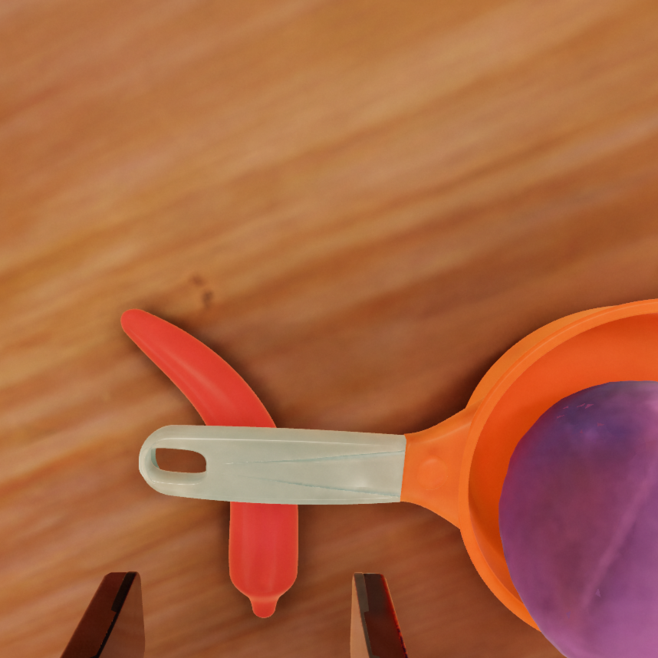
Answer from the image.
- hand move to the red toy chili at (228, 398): 0.6 centimetres to the left, then 4.0 centimetres up, then 2.6 centimetres forward
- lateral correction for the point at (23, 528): left
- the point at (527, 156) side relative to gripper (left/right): right
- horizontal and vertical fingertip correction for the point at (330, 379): 2.1 centimetres to the right, then 4.1 centimetres up
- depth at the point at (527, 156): 14.4 centimetres
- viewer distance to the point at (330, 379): 15.6 centimetres
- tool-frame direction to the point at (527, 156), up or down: up
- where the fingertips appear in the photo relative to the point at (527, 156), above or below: below
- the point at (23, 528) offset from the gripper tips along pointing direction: 4.2 centimetres
